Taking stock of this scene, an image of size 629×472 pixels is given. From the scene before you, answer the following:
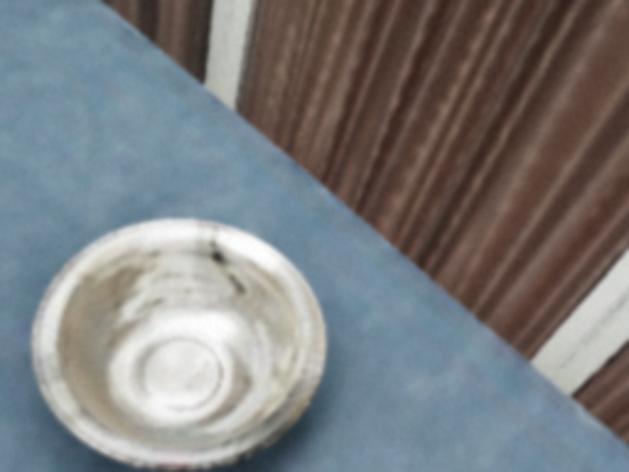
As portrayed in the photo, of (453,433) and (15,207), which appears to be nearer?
(453,433)

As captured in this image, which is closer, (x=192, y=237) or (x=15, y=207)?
(x=192, y=237)

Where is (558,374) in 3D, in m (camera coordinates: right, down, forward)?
(0.286, 0.162, 0.913)

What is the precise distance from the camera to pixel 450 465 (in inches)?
16.74

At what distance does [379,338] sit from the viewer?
464mm

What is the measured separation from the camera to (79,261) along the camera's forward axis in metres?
0.408

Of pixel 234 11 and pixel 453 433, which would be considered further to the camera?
pixel 234 11

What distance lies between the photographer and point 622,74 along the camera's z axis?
67.2cm

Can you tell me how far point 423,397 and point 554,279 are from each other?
455 millimetres

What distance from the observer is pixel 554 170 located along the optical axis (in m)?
0.778

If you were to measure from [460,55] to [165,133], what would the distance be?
376 mm

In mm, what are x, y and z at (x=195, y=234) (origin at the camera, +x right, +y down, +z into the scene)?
(-62, 0, 431)

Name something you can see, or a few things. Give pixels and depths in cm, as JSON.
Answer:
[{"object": "bowl", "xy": [175, 330], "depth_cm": 44.3}]

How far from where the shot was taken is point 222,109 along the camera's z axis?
54.6cm

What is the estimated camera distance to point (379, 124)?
929mm

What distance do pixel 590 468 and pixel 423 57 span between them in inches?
19.74

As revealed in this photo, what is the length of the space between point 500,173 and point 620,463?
43.3 cm

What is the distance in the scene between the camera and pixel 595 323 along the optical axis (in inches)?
32.65
